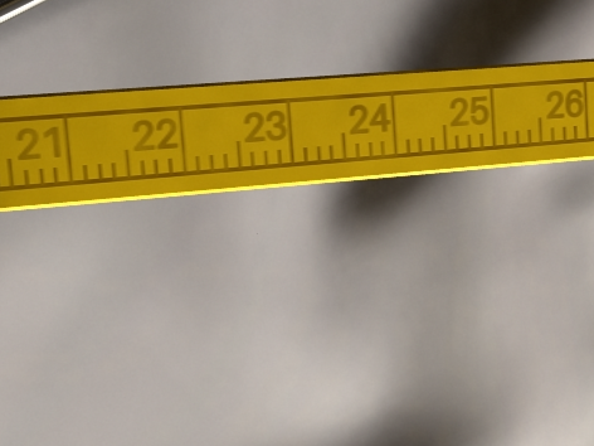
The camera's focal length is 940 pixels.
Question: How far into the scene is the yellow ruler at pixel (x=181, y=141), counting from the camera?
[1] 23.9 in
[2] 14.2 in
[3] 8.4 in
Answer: 3

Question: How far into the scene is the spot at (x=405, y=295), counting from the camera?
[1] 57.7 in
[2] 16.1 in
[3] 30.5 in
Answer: 2

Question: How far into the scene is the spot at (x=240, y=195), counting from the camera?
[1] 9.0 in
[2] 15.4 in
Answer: 2

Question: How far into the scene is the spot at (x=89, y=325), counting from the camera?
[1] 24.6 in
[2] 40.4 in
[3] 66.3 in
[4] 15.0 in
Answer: 4

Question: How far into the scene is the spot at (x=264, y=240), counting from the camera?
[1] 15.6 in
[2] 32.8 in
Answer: 1

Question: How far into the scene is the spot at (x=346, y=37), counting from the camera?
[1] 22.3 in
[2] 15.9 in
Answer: 2

